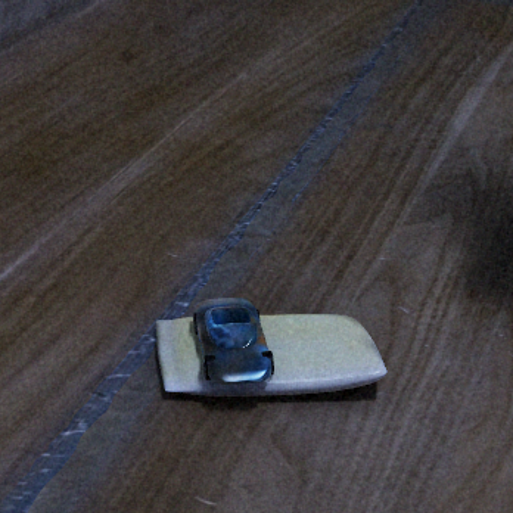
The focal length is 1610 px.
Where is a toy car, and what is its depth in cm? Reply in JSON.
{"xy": [239, 344], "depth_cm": 74.7}
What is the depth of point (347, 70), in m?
1.243
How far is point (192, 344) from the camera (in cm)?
76.8
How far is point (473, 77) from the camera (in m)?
1.269
